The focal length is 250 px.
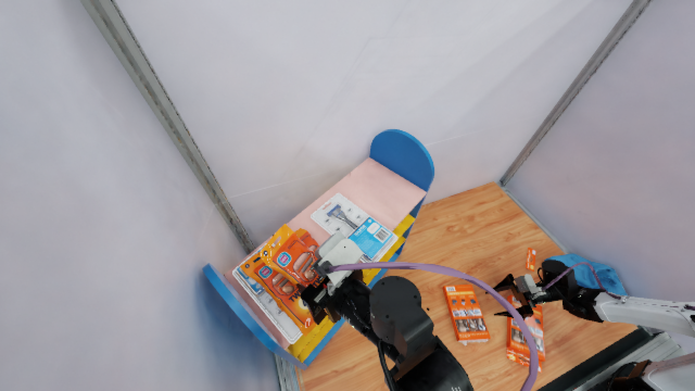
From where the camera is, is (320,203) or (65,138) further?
(320,203)

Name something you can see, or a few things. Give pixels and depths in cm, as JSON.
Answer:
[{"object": "orange razor box", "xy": [460, 311], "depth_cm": 85.1}]

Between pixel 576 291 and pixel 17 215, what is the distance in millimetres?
1076

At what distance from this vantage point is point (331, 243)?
0.320m

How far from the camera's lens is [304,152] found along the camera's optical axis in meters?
0.656

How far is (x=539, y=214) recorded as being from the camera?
1146mm

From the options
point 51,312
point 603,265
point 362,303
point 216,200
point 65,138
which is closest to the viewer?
point 51,312

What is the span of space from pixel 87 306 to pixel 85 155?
143 mm

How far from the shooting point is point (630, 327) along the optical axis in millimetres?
848

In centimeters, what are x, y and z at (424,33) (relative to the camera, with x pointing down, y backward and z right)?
(-34.3, -53.0, 16.2)

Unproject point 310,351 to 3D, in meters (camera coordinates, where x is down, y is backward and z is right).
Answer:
(0.416, -0.670, -0.100)

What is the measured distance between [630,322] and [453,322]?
0.419m

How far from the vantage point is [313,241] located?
549mm

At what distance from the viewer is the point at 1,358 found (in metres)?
0.138

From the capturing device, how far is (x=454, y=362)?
0.922ft

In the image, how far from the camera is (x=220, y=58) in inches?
16.93

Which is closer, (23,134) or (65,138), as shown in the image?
(23,134)

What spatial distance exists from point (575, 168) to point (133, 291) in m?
1.306
